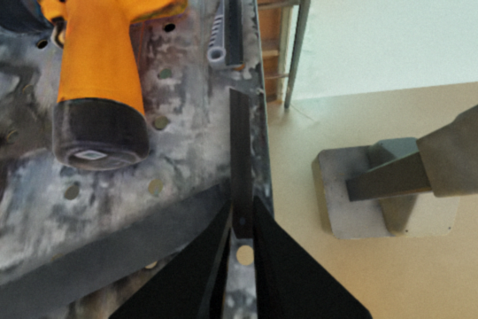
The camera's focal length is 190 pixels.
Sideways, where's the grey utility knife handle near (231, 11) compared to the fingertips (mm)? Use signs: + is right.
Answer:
-12
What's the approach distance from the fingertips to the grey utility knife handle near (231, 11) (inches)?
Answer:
5.4
